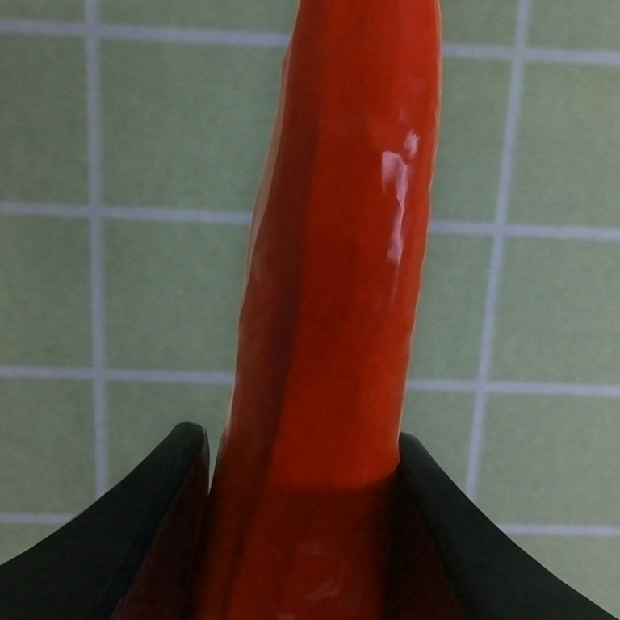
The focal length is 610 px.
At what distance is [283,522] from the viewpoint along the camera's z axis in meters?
0.09

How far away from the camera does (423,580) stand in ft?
0.27

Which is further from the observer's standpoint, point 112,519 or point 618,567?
point 618,567

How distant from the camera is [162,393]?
152mm

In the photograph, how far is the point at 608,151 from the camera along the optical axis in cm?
14.3

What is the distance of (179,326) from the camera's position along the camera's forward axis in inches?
5.85

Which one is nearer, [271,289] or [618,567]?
[271,289]

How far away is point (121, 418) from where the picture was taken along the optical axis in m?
0.15

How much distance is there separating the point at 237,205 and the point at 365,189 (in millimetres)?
67

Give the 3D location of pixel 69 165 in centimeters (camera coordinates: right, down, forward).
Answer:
(-5.5, -3.3, 14.0)

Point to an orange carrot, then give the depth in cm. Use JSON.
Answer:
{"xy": [379, 95], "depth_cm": 7.9}

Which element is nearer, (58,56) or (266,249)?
(266,249)

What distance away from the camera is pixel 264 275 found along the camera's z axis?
9.0 cm

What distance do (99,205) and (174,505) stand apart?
0.08 m

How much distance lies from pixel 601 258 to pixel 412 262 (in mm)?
83

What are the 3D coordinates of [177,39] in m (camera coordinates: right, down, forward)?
(-0.029, -0.060, 0.135)

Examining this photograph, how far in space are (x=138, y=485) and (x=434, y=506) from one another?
4.2 cm

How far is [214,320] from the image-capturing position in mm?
149
